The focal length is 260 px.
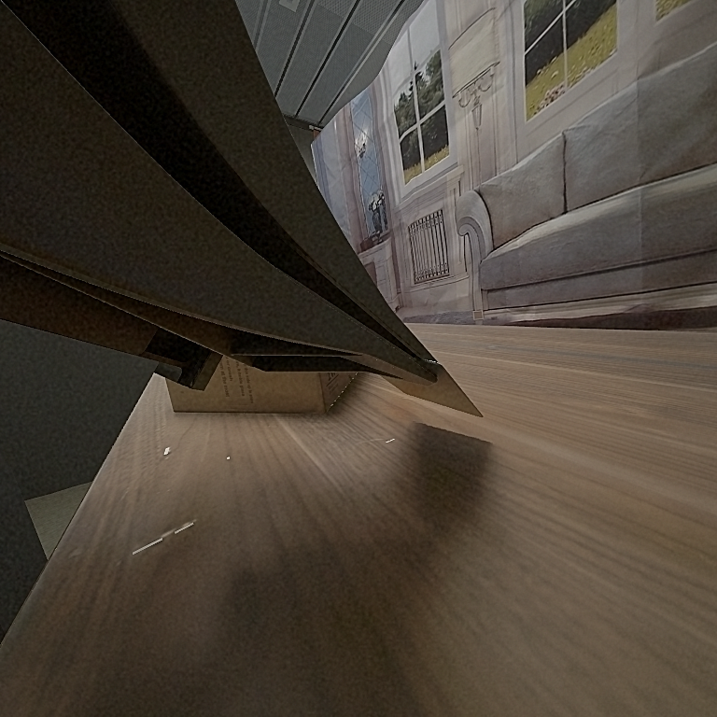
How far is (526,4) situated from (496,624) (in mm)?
952

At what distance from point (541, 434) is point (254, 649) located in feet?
0.559

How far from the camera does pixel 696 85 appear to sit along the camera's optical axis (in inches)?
14.82

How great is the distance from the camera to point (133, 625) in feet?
0.255

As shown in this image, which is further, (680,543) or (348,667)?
(680,543)

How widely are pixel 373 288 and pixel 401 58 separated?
1088 mm

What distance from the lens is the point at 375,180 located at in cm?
95.1

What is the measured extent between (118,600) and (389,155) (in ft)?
3.633

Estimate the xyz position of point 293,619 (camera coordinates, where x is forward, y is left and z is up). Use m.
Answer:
(0.076, 0.019, -0.075)

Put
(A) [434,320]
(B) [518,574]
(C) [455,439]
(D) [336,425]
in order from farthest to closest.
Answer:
(A) [434,320]
(D) [336,425]
(C) [455,439]
(B) [518,574]

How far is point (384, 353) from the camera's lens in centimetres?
8.5

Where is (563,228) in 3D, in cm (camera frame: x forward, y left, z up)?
(52.4, -40.8, 25.9)

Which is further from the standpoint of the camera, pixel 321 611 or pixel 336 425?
pixel 336 425

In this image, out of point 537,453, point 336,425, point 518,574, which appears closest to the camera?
point 518,574

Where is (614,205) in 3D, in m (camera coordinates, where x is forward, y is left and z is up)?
(0.459, -0.446, 0.266)

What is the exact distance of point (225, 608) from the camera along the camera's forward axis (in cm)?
8.0

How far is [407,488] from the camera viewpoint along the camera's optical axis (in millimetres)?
125

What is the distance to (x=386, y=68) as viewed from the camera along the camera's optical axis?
81.3cm

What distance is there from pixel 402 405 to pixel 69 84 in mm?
217

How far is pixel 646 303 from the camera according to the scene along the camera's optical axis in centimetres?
46.1

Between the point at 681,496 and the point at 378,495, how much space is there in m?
0.125

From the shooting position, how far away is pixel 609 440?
151 millimetres
